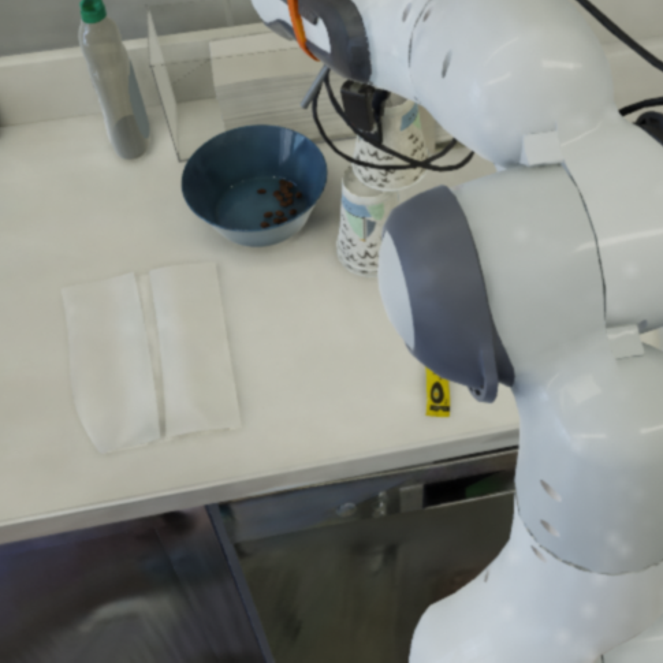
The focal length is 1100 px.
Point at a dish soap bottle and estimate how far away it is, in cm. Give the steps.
Position in the image: (116, 111)
Endpoints: (95, 93), (136, 80)
Size in the image = √((136 - 95)² + (93 - 80)²) = 43 px
True size ≈ 5.4 cm
Depth = focal length · true size / size in the image = 1100 · 5.4 / 43 = 138.1 cm
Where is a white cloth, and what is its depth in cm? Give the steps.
Position in the image: (181, 386)
Endpoints: (69, 370), (228, 344)
Size in the image = √((228 - 69)² + (370 - 344)²) = 161 px
True size ≈ 17.6 cm
Depth = focal length · true size / size in the image = 1100 · 17.6 / 161 = 120.2 cm
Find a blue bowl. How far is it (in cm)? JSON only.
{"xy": [239, 164], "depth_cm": 139.6}
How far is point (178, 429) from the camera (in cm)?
117.7
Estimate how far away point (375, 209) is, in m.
1.241
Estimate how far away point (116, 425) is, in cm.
118.5
